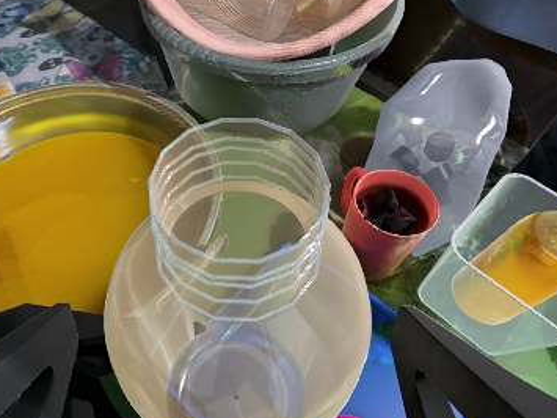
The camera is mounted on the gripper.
(1) The clear empty plastic bottle seen at <265, 7> — depth?
Solution: Roughly 16.3 inches.
(2) How far is the surface at <532, 252> from the surface at <383, 362>?
Solution: Approximately 6.4 inches.
(3) Could you check if the surface at <76, 297> is closer to the camera than 6 inches?
Solution: No.
(4) For the log: distance between the clear empty plastic bottle seen at <265, 7> and the surface at <55, 231>?
Solution: Looks like 11.6 inches.
(5) distance from camera to the surface at <309, 91>?
Solution: Around 19.6 inches.
